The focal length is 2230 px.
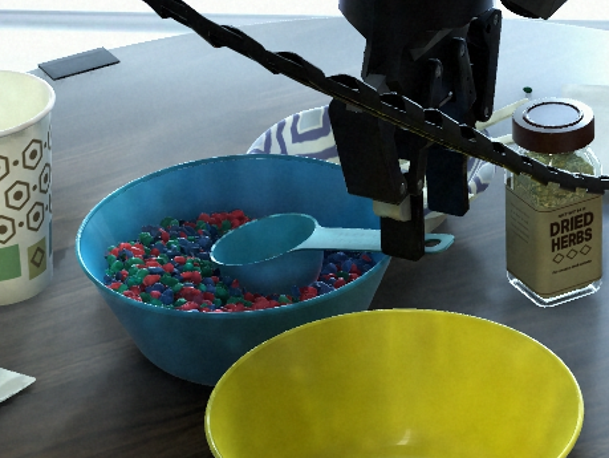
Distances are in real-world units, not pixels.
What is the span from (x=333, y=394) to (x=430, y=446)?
2.16 inches

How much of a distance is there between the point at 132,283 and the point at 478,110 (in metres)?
0.203

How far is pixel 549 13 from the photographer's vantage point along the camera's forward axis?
982mm

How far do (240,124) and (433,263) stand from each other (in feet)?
0.741

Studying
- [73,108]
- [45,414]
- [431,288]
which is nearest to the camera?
[45,414]

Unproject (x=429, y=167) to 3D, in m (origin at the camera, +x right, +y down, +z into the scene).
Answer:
(0.065, -0.032, 1.152)

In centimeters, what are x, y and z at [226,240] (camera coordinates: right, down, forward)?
(-4.3, 0.7, 122.3)

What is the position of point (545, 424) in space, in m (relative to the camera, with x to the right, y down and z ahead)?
(0.115, 0.093, 1.059)

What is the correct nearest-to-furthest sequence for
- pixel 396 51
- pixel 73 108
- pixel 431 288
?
1. pixel 396 51
2. pixel 431 288
3. pixel 73 108

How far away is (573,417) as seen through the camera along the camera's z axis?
3.368ft

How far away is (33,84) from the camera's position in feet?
4.150

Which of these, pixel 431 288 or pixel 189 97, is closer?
pixel 431 288

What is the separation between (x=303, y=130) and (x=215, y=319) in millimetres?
273

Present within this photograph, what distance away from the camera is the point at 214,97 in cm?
149.1

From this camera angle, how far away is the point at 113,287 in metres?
1.178

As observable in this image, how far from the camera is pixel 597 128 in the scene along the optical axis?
1394mm

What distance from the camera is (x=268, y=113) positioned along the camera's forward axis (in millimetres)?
1465

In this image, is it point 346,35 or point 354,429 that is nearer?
point 354,429

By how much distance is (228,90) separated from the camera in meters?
1.499

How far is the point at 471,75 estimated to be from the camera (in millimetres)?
1113

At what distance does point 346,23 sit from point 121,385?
476mm

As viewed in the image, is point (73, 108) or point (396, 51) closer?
point (396, 51)

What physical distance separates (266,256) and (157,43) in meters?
0.378
